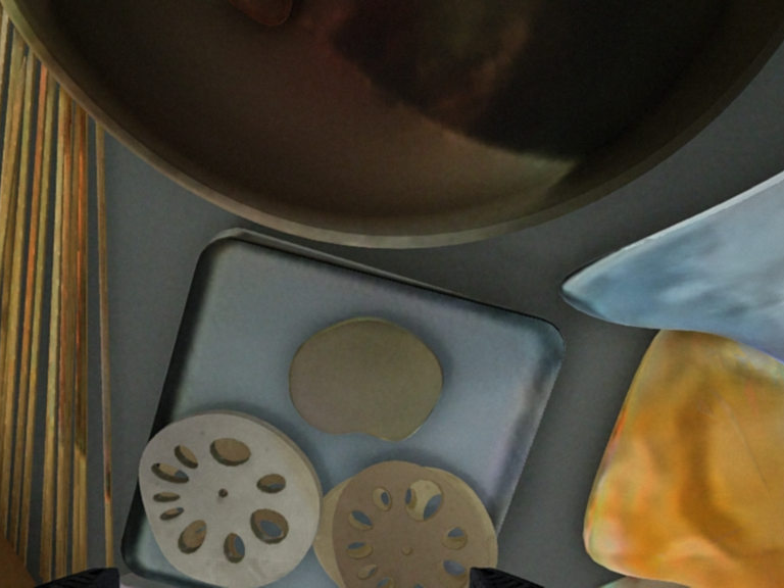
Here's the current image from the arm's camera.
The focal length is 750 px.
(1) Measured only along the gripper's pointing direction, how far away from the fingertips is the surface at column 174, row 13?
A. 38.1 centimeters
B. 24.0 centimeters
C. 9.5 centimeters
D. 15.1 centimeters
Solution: C.
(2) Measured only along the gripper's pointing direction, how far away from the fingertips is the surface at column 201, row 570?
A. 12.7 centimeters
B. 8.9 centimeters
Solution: B.
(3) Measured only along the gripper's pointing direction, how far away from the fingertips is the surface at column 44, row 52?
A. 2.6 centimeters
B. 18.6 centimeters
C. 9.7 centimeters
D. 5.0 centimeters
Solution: D.
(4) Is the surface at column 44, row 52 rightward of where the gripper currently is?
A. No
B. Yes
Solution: A.
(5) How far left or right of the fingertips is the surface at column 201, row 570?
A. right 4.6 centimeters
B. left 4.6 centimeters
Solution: B.
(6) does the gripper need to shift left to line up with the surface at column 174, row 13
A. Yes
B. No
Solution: A.
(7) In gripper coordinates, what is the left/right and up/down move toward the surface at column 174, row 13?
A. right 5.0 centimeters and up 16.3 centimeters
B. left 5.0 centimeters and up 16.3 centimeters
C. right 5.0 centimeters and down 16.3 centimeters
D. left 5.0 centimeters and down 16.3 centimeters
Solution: B.
